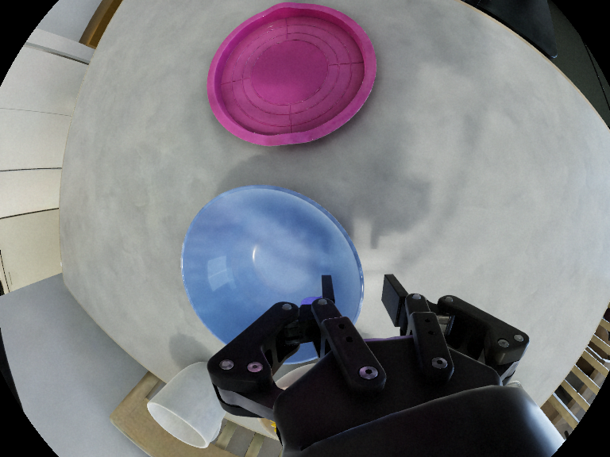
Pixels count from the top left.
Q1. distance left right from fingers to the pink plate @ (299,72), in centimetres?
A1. About 4.8 centimetres to the left.

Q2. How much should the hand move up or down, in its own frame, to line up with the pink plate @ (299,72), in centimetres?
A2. It's 19.0 centimetres up in the gripper's frame.

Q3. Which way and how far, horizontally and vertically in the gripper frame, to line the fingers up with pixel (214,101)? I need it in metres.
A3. The gripper should go 0.138 metres to the left and 0.162 metres up.

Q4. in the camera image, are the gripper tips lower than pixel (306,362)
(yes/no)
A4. No.

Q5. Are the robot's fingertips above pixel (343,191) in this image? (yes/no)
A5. No.

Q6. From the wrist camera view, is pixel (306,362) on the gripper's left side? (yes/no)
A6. Yes

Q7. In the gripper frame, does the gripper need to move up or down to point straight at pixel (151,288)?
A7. In the gripper's frame, the vertical direction toward pixel (151,288) is down.

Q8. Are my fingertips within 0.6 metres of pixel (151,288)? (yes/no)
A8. Yes

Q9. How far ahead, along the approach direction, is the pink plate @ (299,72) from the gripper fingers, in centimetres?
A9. 7.3 centimetres.

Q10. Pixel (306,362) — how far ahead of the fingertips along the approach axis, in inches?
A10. 2.5 inches.

